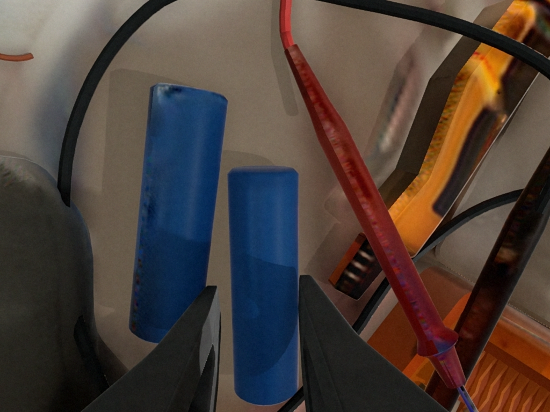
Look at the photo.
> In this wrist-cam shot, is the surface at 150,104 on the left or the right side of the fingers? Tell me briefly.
Easy: left.
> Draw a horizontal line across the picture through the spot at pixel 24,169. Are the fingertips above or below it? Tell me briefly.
In the picture, the fingertips are below the spot at pixel 24,169.
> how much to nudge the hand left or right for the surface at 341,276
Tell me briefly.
Looks like 0.023 m right.
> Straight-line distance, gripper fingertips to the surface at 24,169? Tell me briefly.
About 0.065 m.
